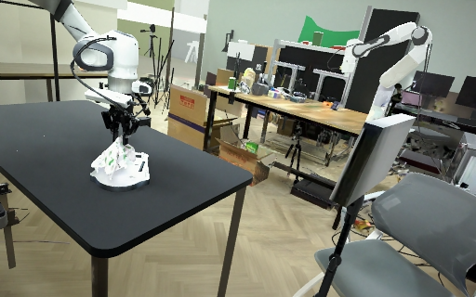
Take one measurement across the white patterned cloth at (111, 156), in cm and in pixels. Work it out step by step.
Actual span ≈ 7.8 cm
Opposite edges: (105, 150), (122, 167)
Span in pixels = √((122 − 105)² + (167 − 150)²) = 24 px
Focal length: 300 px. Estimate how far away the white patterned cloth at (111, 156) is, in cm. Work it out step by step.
Distance from the camera = focal length × actual span / span in pixels = 300 × 7.8 / 24 = 97.5 cm
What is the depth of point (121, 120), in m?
0.964
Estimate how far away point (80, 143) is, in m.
1.236
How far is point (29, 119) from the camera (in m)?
1.397
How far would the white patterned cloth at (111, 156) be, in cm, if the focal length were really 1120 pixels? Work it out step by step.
Distance from the camera = focal length × actual span / span in pixels = 1120 × 7.8 / 24 = 364.0 cm
